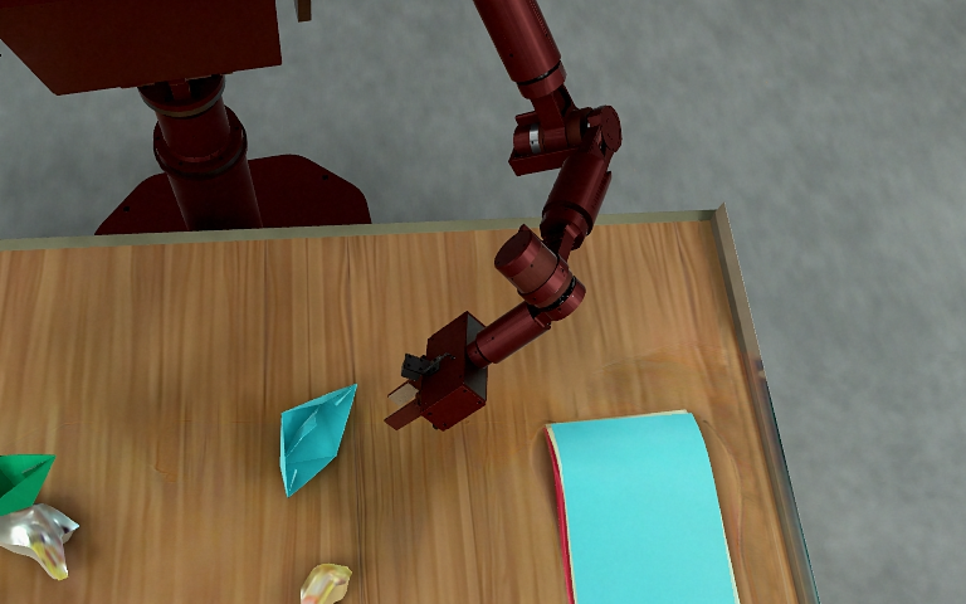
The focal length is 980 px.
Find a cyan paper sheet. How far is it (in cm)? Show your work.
Location: (621, 493)
Edges: (568, 525), (718, 502)
Size in the image = sqrt((718 - 568)**2 + (525 - 502)**2) = 152 px
Physical size ~ 21.6 cm
Depth = focal length * physical size / size in the image = 980 * 21.6 / 152 = 139.3 cm
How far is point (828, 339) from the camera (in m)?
2.28
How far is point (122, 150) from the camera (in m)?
2.35
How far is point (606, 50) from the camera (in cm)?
261.1
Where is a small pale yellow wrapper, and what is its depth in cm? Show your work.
Location: (328, 584)
Edges: (303, 583), (348, 583)
Size in the image = 348 - 303 = 45 px
Physical size ~ 5.8 cm
Depth = focal length * physical size / size in the image = 980 * 5.8 / 45 = 126.3 cm
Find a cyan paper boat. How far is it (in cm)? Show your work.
Location: (320, 444)
Edges: (290, 495), (320, 396)
Size in the image = sqrt((320 - 290)**2 + (495 - 396)**2) = 103 px
Physical size ~ 14.7 cm
Depth = focal length * physical size / size in the image = 980 * 14.7 / 103 = 139.9 cm
